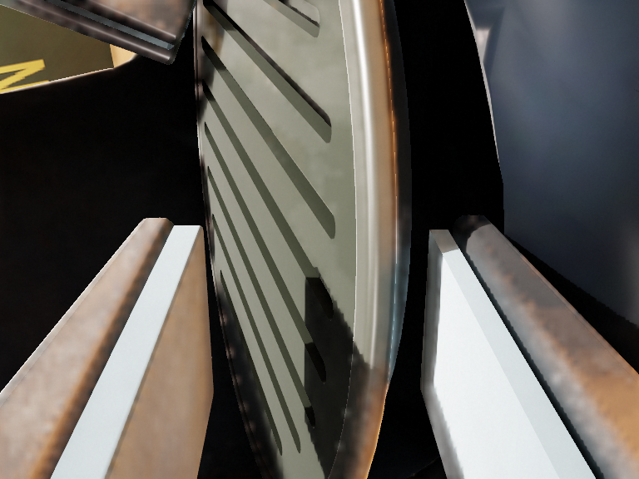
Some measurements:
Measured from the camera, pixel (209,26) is 145 mm away.
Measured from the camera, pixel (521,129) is 65 mm away.
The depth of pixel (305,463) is 99 mm.
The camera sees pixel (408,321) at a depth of 129 mm.
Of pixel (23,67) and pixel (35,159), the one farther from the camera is pixel (23,67).
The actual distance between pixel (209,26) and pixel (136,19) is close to 18 mm.
